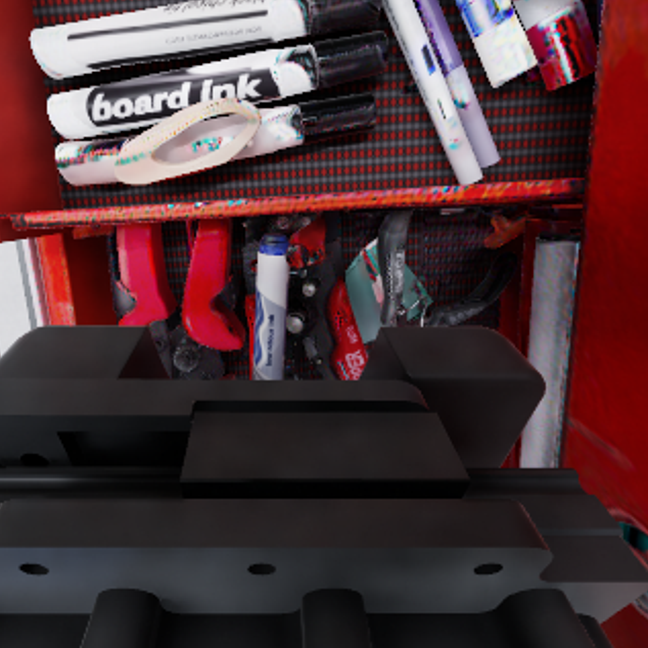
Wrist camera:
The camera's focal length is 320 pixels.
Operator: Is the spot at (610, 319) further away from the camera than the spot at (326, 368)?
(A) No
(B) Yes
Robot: (A) No
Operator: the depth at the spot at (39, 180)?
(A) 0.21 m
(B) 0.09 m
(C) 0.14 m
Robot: (B) 0.09 m
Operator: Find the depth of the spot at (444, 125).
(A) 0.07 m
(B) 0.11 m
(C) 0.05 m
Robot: (B) 0.11 m
